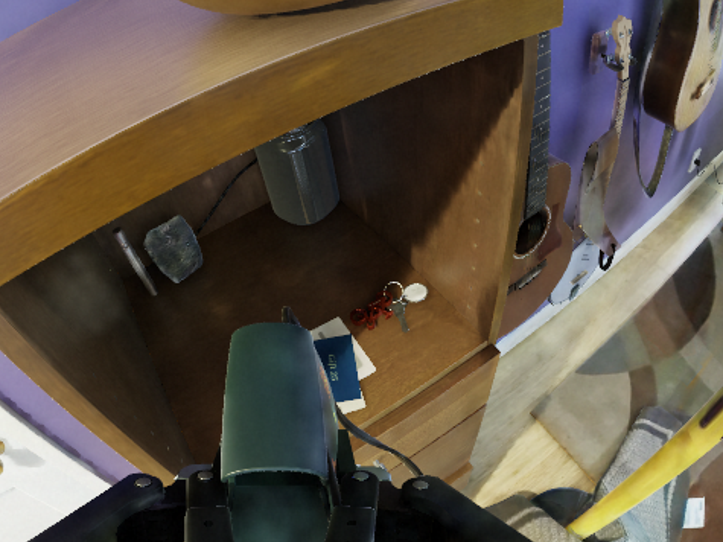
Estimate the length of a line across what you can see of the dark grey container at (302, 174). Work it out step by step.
Physical span ≈ 9.5 cm
Edge pixels: (266, 186), (333, 166)
Span in pixels = √((333 − 266)² + (186 − 166)²) = 70 px
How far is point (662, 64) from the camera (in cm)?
86.2
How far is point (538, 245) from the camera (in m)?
0.936
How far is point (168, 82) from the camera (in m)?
0.189
